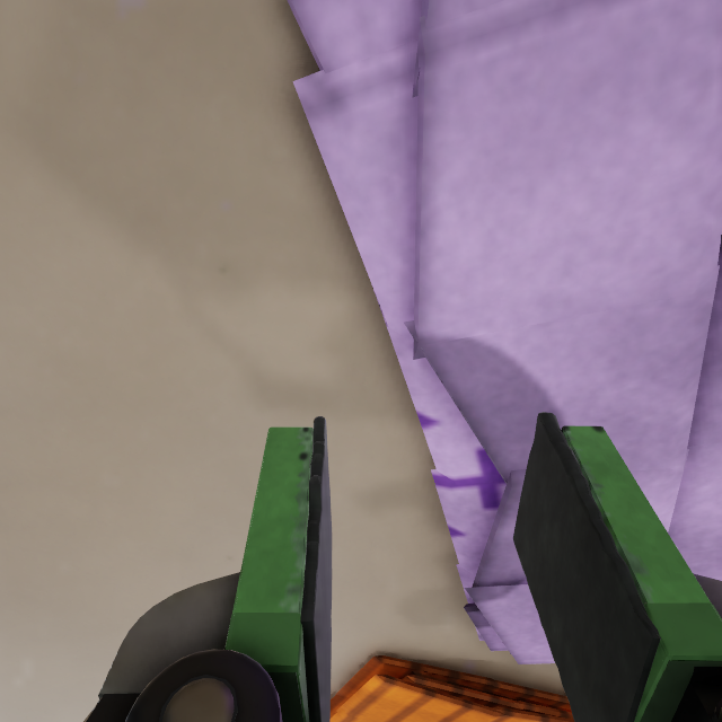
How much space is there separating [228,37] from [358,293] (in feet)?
0.232

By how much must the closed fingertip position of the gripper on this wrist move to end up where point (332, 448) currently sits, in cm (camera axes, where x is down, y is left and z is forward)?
(1.5, 2.1, 11.7)

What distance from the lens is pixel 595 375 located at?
0.150 metres

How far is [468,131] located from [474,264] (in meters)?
0.032

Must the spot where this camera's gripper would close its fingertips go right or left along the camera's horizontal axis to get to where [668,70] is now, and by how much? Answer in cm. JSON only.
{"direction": "right", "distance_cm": 4.9}

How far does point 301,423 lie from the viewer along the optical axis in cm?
19.4

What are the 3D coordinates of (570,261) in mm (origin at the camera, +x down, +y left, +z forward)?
(-24, -51, 128)

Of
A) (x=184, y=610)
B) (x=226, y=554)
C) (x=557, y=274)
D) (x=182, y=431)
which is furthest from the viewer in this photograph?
(x=226, y=554)

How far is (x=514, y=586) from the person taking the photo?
218 mm

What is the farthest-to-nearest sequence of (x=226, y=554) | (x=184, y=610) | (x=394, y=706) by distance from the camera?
(x=394, y=706) → (x=226, y=554) → (x=184, y=610)

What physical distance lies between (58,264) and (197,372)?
0.053m

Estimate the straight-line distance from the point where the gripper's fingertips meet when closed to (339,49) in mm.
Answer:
87

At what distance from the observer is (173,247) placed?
0.149 meters

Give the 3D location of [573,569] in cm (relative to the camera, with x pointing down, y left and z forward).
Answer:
(2.6, -2.6, 6.4)

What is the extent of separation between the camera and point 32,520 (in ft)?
0.833

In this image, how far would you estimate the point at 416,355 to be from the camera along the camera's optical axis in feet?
0.499

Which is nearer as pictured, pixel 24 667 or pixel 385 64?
pixel 385 64

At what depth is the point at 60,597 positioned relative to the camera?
0.309 metres

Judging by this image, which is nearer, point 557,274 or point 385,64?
point 385,64

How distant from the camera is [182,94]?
0.402ft

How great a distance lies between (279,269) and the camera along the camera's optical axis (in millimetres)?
151

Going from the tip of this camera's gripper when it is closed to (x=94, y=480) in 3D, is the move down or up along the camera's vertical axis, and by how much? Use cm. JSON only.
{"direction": "down", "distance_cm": 3.3}

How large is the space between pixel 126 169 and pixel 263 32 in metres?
0.050

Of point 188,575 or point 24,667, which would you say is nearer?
point 188,575

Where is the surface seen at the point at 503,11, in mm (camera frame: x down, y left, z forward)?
(-65, -26, 97)

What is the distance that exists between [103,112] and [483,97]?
3.52 inches

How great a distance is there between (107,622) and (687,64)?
0.385 meters
